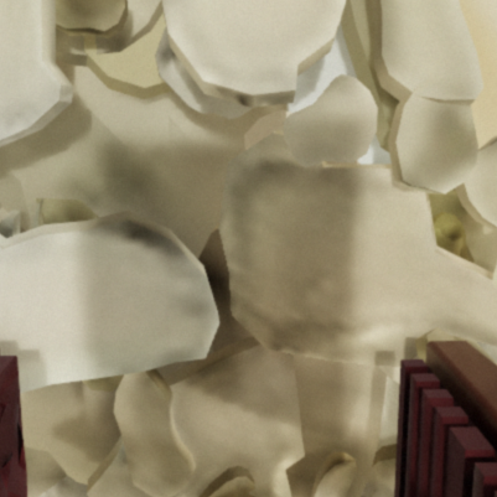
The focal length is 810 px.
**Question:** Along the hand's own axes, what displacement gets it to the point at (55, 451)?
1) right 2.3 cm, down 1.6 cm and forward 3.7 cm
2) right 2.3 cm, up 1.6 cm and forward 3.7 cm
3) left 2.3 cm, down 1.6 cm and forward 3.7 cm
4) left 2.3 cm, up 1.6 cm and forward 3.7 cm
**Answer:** 3

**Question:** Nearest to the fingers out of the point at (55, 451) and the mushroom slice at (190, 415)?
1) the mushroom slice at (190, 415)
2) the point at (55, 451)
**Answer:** 1

